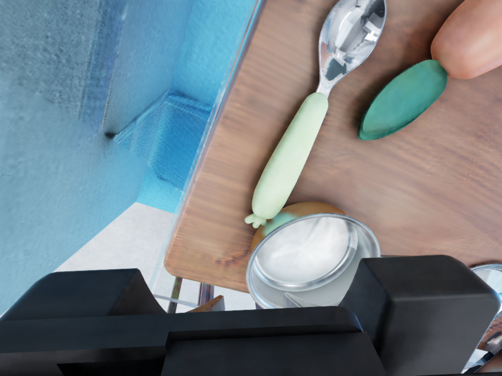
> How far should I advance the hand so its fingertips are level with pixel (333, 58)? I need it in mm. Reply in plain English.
Looks like 55 millimeters.
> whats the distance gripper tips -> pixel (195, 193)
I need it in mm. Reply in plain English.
80 millimeters away.
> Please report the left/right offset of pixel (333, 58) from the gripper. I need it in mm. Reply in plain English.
48 millimeters right.
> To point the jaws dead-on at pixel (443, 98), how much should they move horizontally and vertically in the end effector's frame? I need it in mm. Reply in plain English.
Translate 127 millimeters right and 111 millimeters up.
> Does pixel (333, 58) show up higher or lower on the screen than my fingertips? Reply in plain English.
Pixel (333, 58) is higher in the picture.
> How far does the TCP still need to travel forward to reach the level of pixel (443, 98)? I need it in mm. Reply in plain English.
Pixel (443, 98): 63 millimeters.
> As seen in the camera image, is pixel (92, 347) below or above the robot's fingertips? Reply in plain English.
Pixel (92, 347) appears below the robot's fingertips in the camera image.
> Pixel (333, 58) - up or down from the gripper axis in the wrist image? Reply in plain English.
Up in the wrist-cam view.
